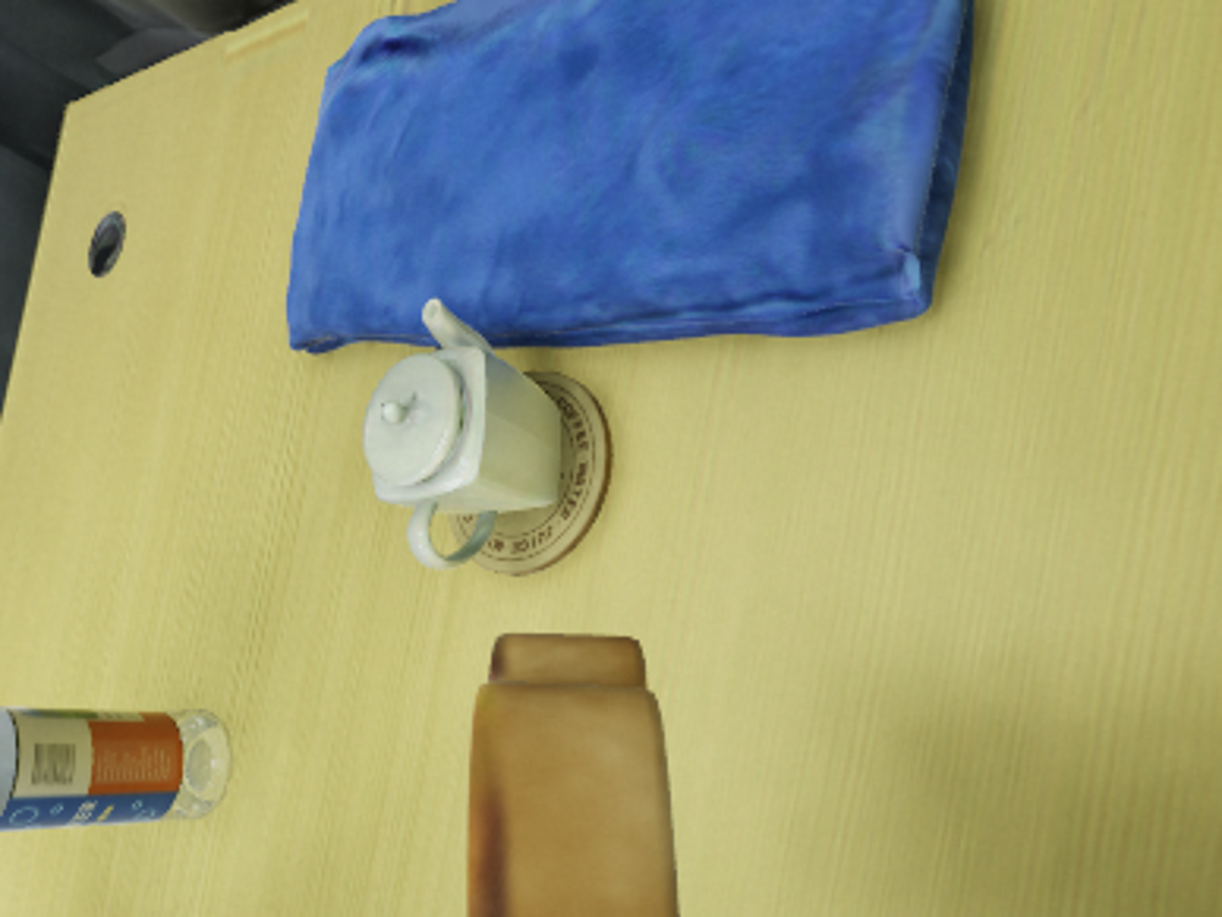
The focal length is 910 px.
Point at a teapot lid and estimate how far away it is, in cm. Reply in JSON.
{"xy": [398, 430], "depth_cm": 36.2}
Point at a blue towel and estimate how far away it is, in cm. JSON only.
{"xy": [499, 149], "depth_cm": 41.6}
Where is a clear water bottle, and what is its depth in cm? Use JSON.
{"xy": [64, 770], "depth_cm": 45.0}
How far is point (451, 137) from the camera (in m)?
0.430
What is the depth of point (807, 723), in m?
0.324
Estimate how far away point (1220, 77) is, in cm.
27.4
